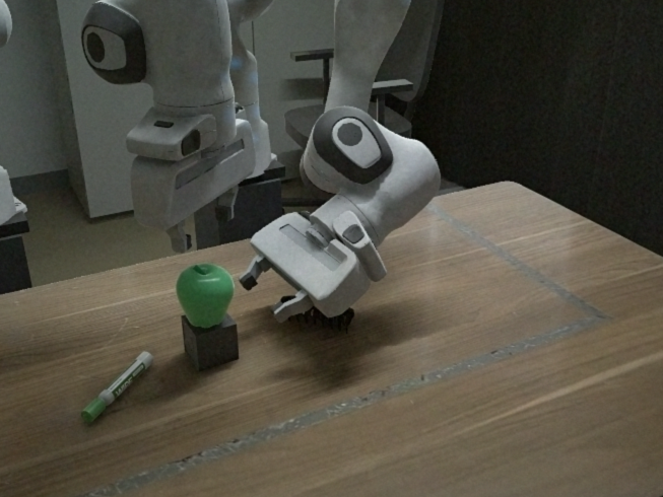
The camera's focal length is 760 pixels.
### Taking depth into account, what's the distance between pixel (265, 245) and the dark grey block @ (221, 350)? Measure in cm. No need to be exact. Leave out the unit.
15

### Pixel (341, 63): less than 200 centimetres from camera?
Yes

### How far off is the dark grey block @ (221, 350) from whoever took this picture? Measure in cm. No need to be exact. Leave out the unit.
96

